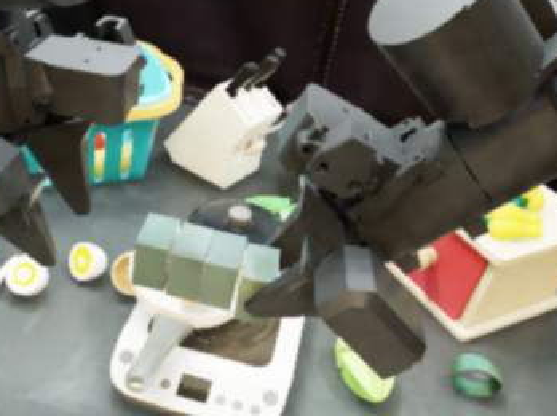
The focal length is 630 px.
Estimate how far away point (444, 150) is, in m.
0.32
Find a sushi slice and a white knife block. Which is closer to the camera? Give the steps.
Sushi slice: pixel (221, 295), depth ≈ 40.4 cm
White knife block: pixel (225, 125), depth ≈ 74.4 cm
Compare the depths: 40.4 < 74.4
Closer: sushi slice
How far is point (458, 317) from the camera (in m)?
0.64
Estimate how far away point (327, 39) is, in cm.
86.2
